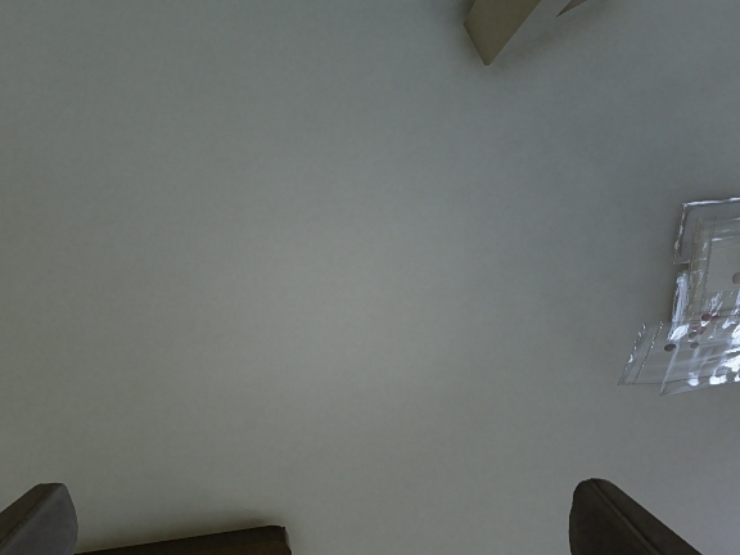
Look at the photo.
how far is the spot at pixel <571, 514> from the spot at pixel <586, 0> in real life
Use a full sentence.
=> The direct distance between the spot at pixel <586, 0> and the spot at pixel <571, 514> works out to 0.172 meters.
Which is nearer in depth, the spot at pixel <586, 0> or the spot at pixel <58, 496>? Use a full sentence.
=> When the spot at pixel <586, 0> and the spot at pixel <58, 496> are compared by distance to the camera, the closer is the spot at pixel <58, 496>.
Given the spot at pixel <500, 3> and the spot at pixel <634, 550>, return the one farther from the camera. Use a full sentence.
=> In this photo, of the spot at pixel <500, 3> and the spot at pixel <634, 550>, the more distant one is the spot at pixel <500, 3>.
